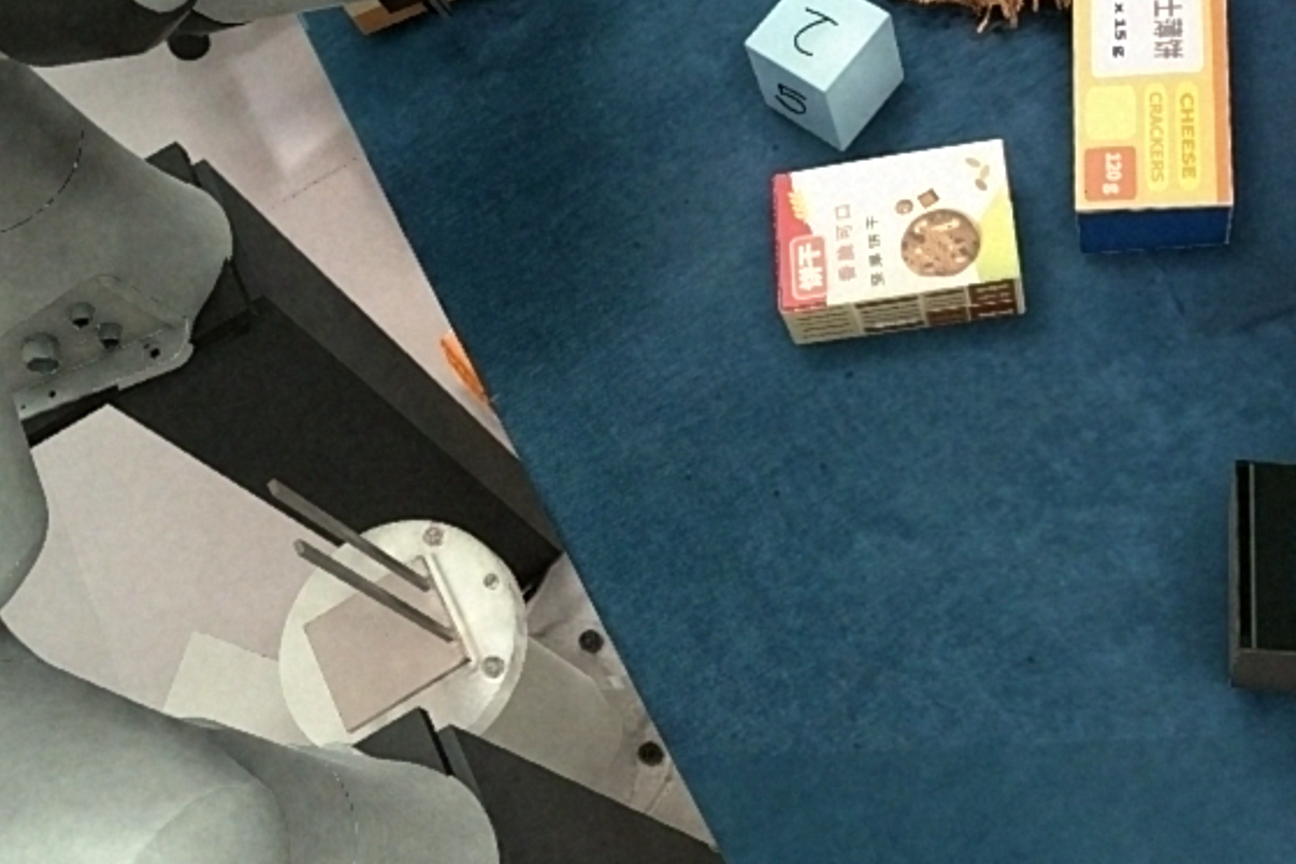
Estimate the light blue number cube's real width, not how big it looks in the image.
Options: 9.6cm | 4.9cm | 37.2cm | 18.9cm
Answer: 9.6cm
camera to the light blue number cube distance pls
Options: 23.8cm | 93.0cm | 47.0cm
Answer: 93.0cm
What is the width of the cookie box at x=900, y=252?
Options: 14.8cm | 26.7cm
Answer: 14.8cm
